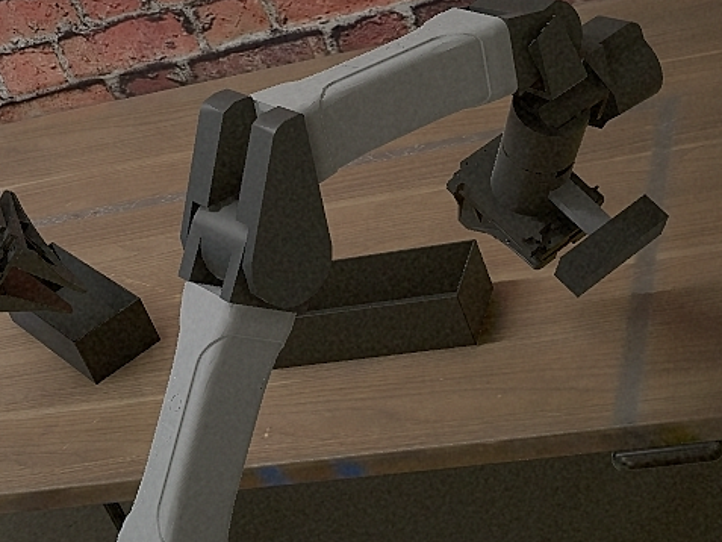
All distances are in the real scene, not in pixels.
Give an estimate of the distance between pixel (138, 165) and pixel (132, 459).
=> approx. 1.8 ft
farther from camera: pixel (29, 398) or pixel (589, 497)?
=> pixel (589, 497)
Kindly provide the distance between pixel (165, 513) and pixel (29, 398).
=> approx. 1.9 ft
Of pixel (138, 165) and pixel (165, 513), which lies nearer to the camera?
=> pixel (165, 513)
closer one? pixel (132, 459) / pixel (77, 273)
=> pixel (132, 459)
